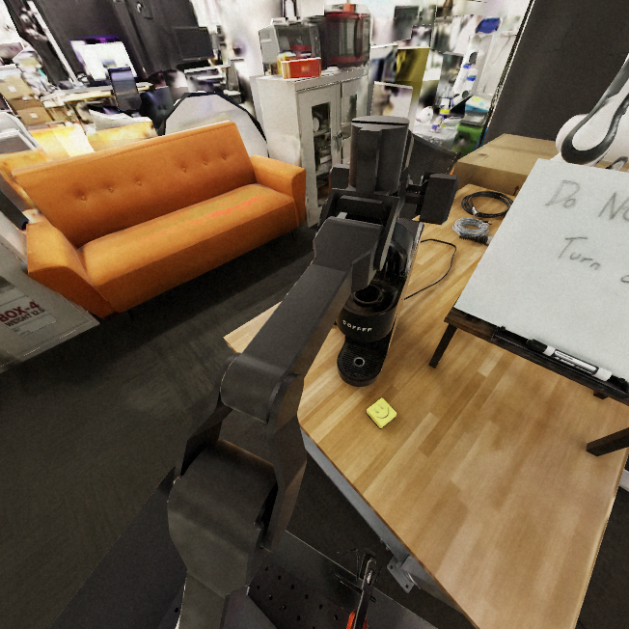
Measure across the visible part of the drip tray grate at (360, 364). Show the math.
Physical size ~ 11.1 cm
Edges: (338, 357), (378, 370)
Apparent size = sqrt((378 - 338)**2 + (370 - 357)**2) = 42 px
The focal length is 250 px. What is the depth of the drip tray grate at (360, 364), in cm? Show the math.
Distance = focal length * physical size / apparent size = 250 * 11.1 / 42 = 66.1 cm
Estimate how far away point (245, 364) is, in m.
0.164
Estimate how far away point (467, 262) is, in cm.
96.8
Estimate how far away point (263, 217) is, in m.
2.003
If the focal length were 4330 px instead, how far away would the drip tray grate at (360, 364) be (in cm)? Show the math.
Distance = focal length * physical size / apparent size = 4330 * 11.1 / 42 = 1144.4 cm
